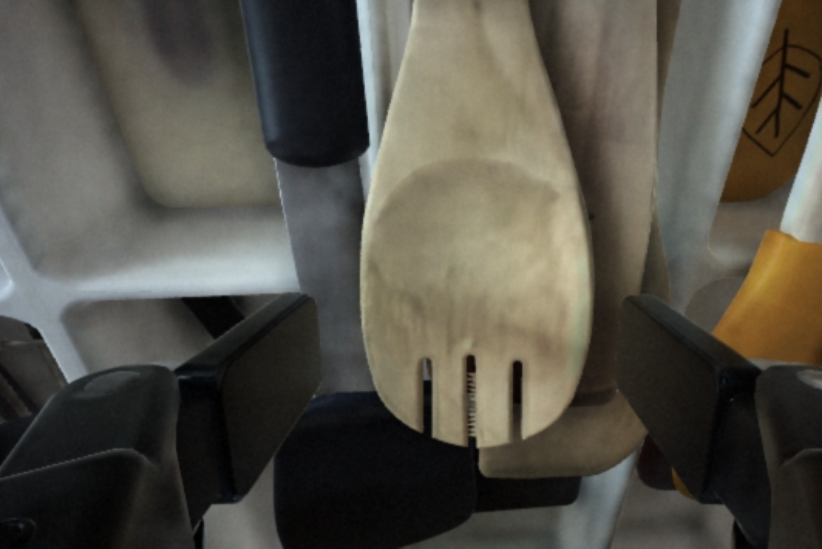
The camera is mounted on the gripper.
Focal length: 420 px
**Question:** Given the gripper's current pointing direction, how far ahead of the fingertips is the wooden spoon at (470, 242)? I need it in millimetres.
**Answer:** It's 9 millimeters.

**Question:** what move, relative to the hand itself, reaches the spot at pixel (468, 339)
I need it in millimetres.
**Answer:** 1 millimeter to the right, 7 millimeters down and 9 millimeters forward in the hand's frame.

**Question:** Gripper needs to face the wooden spoon at (470, 242). What's the shift across and up/down? I need it in millimetres.
**Answer:** 1 millimeter to the right and 19 millimeters up, then it's aligned.

**Question:** The spot at pixel (153, 116) or the spot at pixel (393, 337): which one is nearer the fingertips?
**Answer:** It would be the spot at pixel (393, 337).

